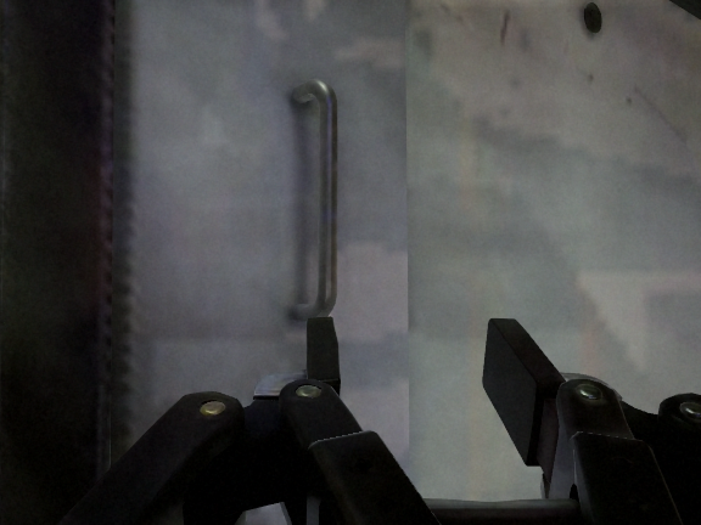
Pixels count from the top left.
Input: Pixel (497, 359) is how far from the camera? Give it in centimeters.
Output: 16 cm
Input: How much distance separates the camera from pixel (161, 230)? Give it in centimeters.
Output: 25 cm
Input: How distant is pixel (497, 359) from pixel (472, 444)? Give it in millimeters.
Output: 230 mm
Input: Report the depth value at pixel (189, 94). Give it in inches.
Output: 10 in
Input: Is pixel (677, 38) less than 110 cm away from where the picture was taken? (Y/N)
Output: Y
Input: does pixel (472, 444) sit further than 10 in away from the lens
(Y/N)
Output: Y
